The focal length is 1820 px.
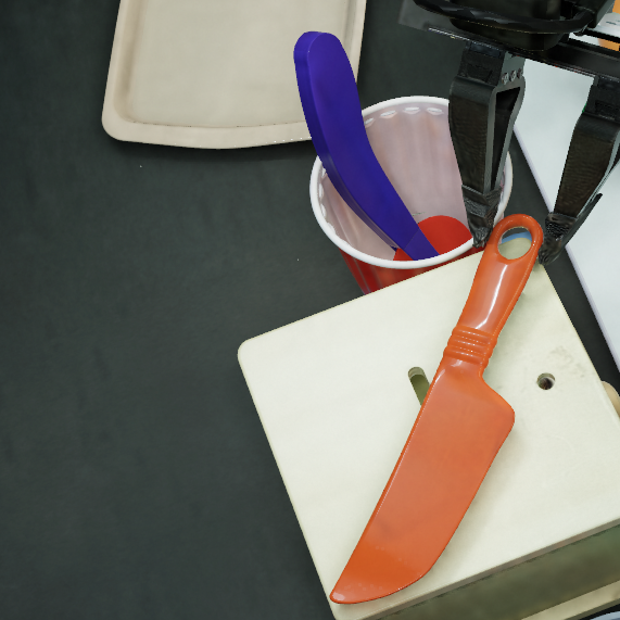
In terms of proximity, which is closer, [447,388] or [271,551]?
[447,388]

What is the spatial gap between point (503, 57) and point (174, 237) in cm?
28.4

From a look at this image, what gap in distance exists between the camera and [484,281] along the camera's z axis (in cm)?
83.5

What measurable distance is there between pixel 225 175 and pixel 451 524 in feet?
1.079

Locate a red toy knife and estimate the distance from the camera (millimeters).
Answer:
[425, 464], 801 millimeters

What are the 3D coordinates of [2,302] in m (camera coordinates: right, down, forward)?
(-0.173, -0.004, 1.026)

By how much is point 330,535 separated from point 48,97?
40.3 cm

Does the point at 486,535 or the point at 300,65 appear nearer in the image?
the point at 486,535

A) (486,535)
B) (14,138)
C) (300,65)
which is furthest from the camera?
(14,138)

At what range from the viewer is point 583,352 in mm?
829

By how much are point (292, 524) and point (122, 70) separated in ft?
1.023

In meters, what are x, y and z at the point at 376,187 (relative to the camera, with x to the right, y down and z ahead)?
(0.033, -0.062, 0.914)

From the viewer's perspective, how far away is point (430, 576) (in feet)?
2.588

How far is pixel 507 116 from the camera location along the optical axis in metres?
0.842

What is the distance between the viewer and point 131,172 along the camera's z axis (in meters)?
1.056

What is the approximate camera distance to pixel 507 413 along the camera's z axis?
0.804 m

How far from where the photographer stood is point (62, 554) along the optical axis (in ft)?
3.098

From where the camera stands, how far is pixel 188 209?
103.7 centimetres
